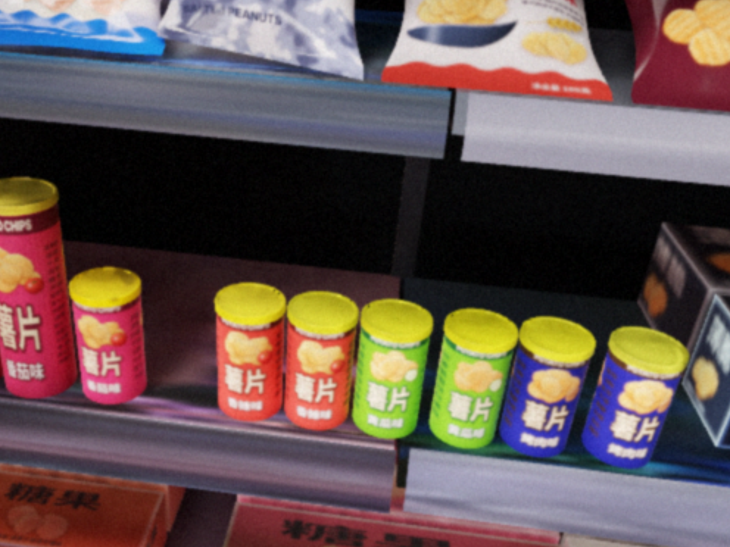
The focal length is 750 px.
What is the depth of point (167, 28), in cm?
56.5
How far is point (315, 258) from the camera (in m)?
1.030
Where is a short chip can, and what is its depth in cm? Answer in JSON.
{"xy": [554, 400], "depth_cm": 68.1}
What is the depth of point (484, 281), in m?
1.016
